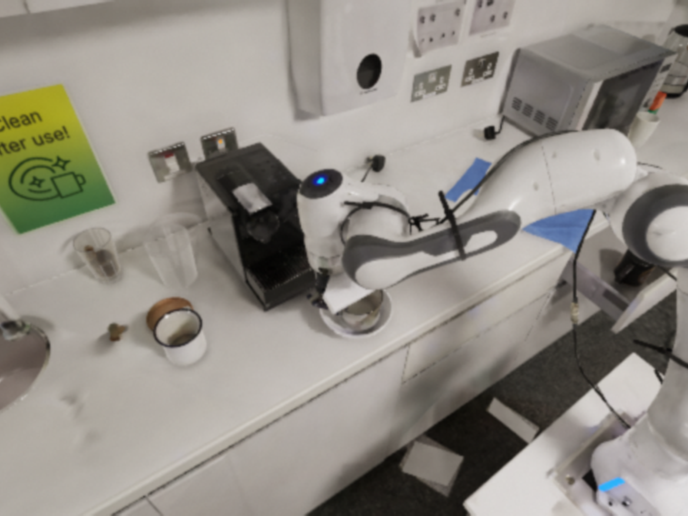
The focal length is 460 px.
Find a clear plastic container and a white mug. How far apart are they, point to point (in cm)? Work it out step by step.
Clear plastic container: pixel (175, 258), depth ≈ 100.7 cm
White mug: pixel (179, 330), depth ≈ 97.9 cm
Gap in the image plane ≈ 15.3 cm
Depth gap = 100.7 - 97.9 = 2.8 cm
Straight-line distance = sqrt(gap in the image plane^2 + depth gap^2) = sqrt(15.3^2 + 2.8^2) = 15.6 cm
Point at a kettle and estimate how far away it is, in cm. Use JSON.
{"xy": [684, 75], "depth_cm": 175.4}
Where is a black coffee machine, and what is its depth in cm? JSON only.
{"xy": [248, 178], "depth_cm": 98.7}
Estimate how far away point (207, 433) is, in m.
0.851
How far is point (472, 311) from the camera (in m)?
1.164
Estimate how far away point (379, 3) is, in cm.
97.1
